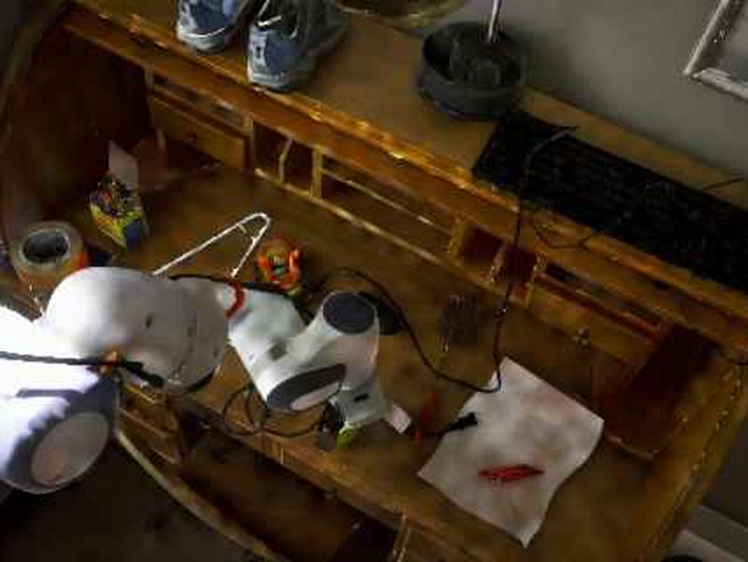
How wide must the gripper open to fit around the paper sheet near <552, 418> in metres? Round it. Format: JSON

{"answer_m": 0.2}

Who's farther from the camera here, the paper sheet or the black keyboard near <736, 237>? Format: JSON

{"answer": "paper sheet"}

